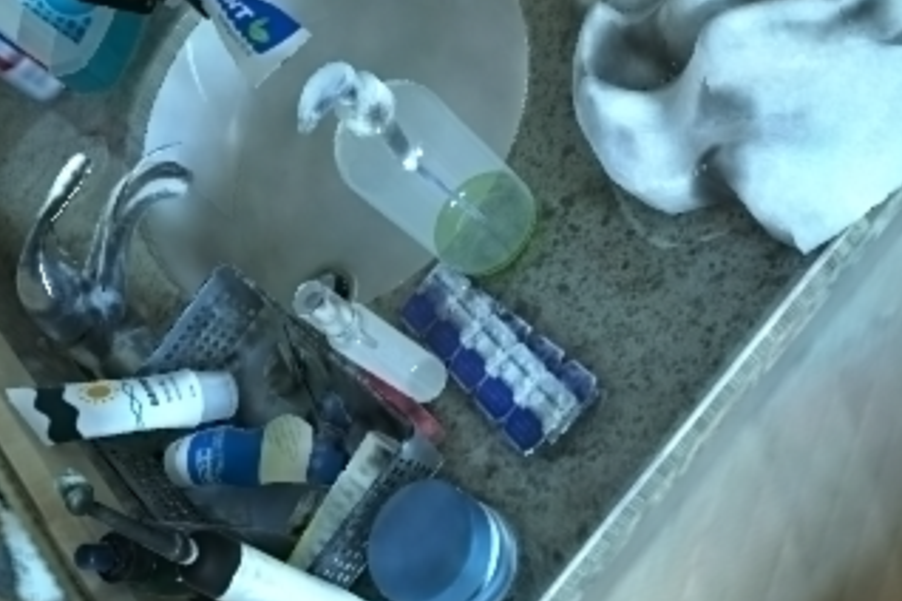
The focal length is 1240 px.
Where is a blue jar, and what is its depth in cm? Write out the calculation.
Pixel: (435, 520)
Edges: (372, 526), (513, 573)
Span in the image = sqrt((513 - 372)^2 + (573 - 526)^2) = 149 px
Physical span ≈ 8.3 cm
Depth = focal length * physical span / span in the image = 1240 * 8.3 / 149 = 69.1 cm
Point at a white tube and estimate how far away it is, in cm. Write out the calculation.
Pixel: (69, 415)
Edges: (25, 417), (237, 393)
Span in the image = sqrt((237 - 25)^2 + (417 - 393)^2) = 213 px
Physical span ≈ 13.9 cm
Depth = focal length * physical span / span in the image = 1240 * 13.9 / 213 = 80.9 cm
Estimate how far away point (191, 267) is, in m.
1.05
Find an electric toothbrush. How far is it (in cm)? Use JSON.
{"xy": [276, 588], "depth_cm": 61.8}
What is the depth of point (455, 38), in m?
1.03
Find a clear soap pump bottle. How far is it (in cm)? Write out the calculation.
Pixel: (452, 194)
Edges: (394, 222), (478, 137)
Span in the image = sqrt((478 - 394)^2 + (222 - 137)^2) = 120 px
Physical span ≈ 7.0 cm
Depth = focal length * physical span / span in the image = 1240 * 7.0 / 120 = 72.3 cm
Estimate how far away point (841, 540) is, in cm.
95.4
